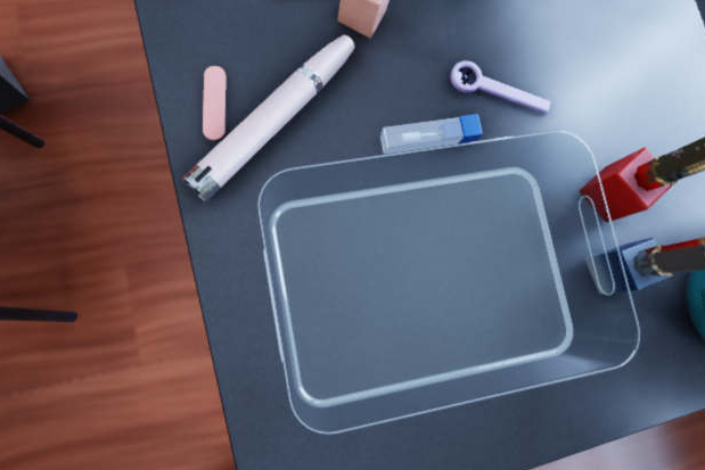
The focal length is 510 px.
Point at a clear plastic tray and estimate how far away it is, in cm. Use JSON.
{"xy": [475, 247], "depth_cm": 32.5}
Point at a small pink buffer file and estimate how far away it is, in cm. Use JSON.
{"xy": [212, 106], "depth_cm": 31.8}
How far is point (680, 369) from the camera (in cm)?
33.4
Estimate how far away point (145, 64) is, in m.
1.074
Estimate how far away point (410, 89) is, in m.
0.341
